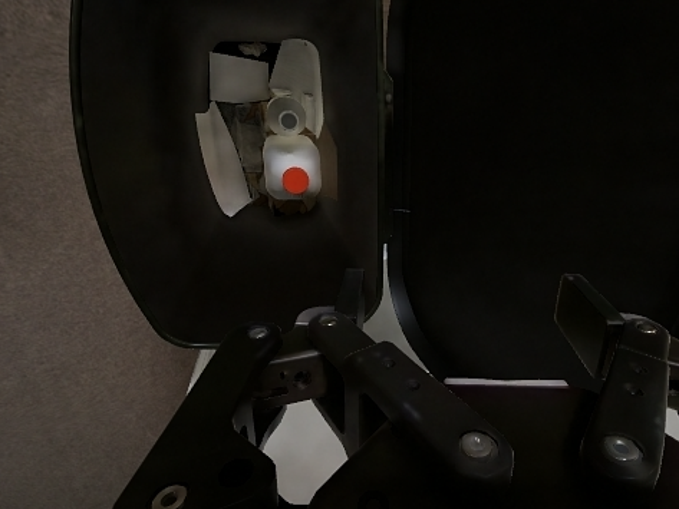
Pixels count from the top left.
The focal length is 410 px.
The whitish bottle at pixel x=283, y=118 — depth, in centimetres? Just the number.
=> 59.1
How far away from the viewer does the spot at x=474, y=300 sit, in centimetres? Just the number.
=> 35.7
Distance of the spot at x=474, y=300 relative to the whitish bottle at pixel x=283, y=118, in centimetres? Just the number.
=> 38.8
